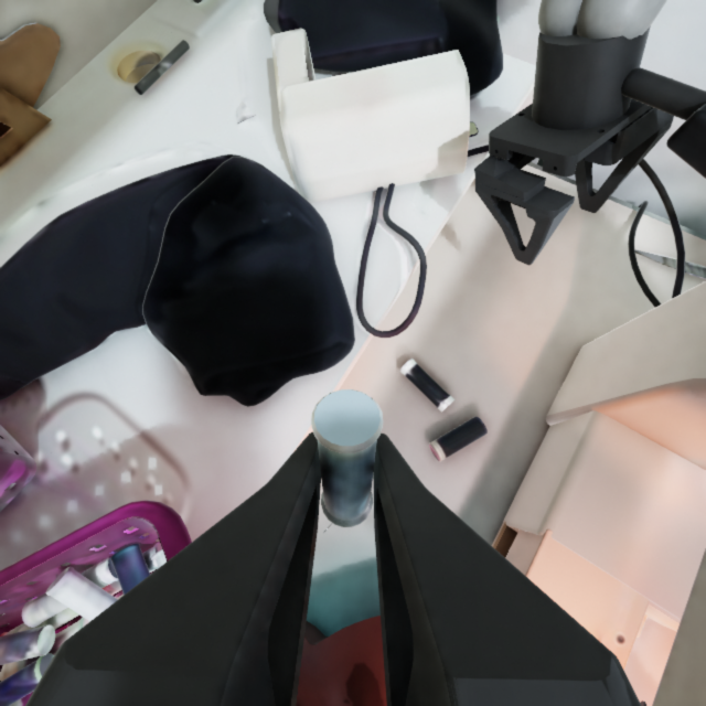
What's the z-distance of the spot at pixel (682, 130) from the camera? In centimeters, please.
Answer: 20.7
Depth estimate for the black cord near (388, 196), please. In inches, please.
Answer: 14.6
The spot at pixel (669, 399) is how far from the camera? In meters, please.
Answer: 0.244
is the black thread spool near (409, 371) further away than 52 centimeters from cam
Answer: no
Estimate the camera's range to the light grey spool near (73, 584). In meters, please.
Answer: 0.233
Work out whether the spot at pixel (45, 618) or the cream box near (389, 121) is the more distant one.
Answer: cream box near (389, 121)
